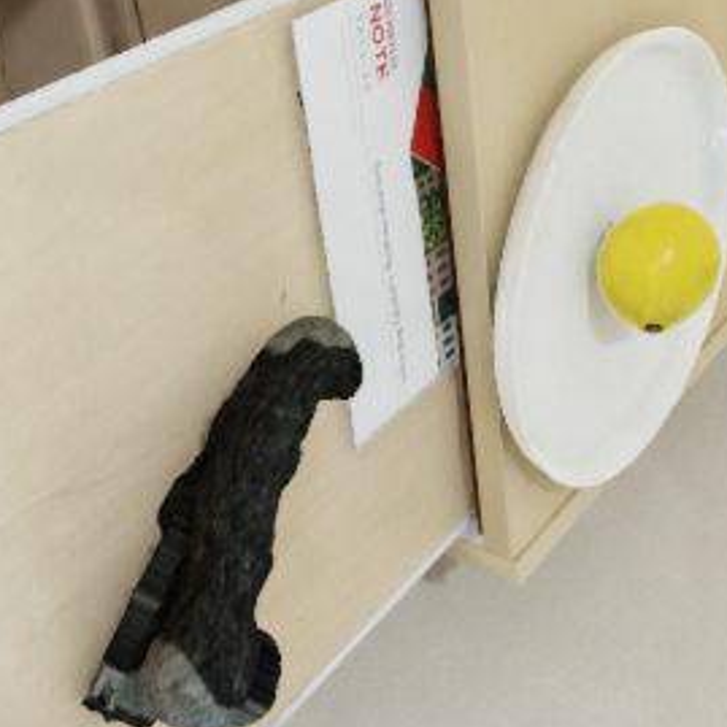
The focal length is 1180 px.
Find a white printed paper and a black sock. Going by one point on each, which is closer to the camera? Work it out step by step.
White printed paper: pixel (390, 312), depth ≈ 57.2 cm
Black sock: pixel (209, 639), depth ≈ 41.5 cm
Comparison: 41.5 < 57.2
Closer to the camera: black sock
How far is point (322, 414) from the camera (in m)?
0.555
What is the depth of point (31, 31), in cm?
69.1
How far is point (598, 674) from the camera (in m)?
0.734
